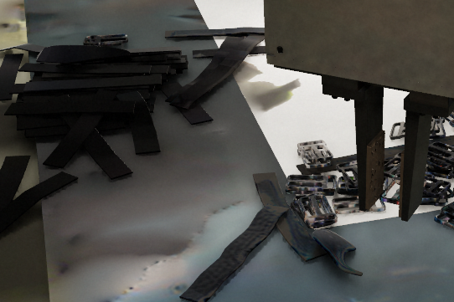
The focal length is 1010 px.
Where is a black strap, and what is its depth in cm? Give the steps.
Position in the image: (118, 71)
Edges: (20, 67), (149, 70)
Span in the image = sqrt((149 - 20)^2 + (70 - 67)^2) = 129 px
Physical span ≈ 11.1 cm
Distance = focal length * physical span / span in the image = 1010 * 11.1 / 129 = 86.9 cm
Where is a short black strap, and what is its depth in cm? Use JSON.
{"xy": [276, 197], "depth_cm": 70.1}
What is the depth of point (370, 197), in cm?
62.2
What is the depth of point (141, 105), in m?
0.806
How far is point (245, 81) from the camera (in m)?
0.878
